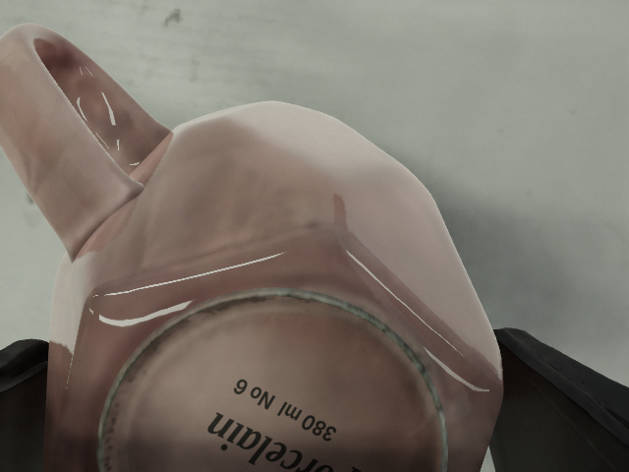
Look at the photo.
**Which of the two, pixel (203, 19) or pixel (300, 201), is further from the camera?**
pixel (203, 19)

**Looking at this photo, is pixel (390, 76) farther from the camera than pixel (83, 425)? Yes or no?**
yes

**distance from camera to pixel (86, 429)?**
approximately 9.9 centimetres

